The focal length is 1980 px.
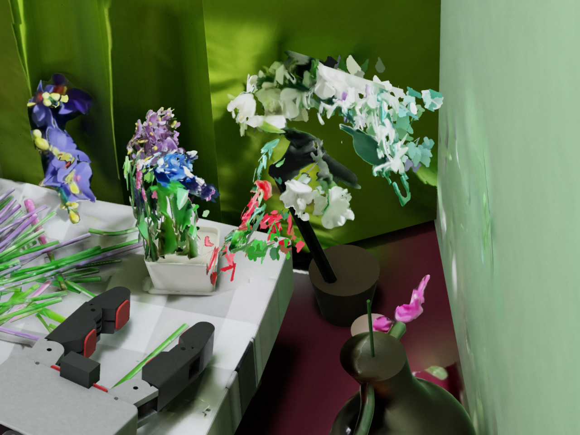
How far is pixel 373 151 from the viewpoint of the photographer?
7.869 ft

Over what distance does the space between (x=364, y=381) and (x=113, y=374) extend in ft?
1.014

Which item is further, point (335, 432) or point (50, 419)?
point (335, 432)

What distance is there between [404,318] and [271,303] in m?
0.229

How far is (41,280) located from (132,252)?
12.4cm

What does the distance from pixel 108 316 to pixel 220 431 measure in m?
0.194

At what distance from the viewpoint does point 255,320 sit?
8.066ft

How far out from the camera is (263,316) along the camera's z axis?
2.468m

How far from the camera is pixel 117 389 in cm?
225.1

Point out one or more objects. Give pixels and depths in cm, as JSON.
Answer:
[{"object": "purple-blue flower stem", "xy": [62, 167], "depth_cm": 260.3}, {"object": "white pot", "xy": [163, 259], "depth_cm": 247.4}, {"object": "purple rod", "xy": [60, 245], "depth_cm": 254.9}, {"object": "white flowering tree", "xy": [345, 281], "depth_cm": 275.0}]

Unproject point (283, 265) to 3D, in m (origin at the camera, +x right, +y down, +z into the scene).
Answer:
(-0.008, 0.062, 2.529)

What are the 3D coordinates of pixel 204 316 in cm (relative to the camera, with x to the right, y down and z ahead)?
(-10.7, 12.4, 246.6)

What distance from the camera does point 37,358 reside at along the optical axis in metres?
2.286

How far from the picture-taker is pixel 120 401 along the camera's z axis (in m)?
2.230

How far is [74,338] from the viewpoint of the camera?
7.626 feet

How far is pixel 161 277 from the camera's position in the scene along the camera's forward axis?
8.137 feet

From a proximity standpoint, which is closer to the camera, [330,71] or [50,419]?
[50,419]
